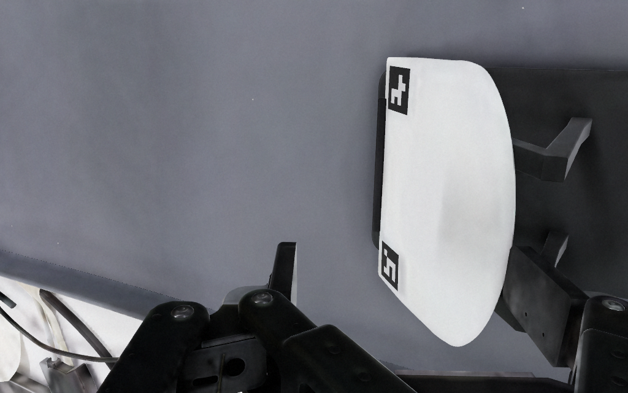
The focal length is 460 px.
Camera-to-white semi-oval board at pixel (471, 204) range? Report lengths in centimetres.

17.3 cm.

which is nearer, the spot at (211, 188) or the spot at (535, 101)

The spot at (535, 101).

Estimate depth: the spot at (428, 341). Report lengths in centimetres.

27.1 cm.

Which one is more distant from the lens: the spot at (90, 174) or the spot at (473, 37)?

The spot at (90, 174).

What's the range from the camera to the spot at (380, 163)? Report lengths in centimetres.

23.8 cm.

Is the spot at (5, 3) out past 80 cm from the camera?

No.

What distance separates the white semi-oval board at pixel (471, 204) from the spot at (535, 101)? Report lengths in centimetres.

6.9 cm.

how far the spot at (211, 188) from the spot at (380, 163)
Report lengths in centimetres.

12.1 cm.

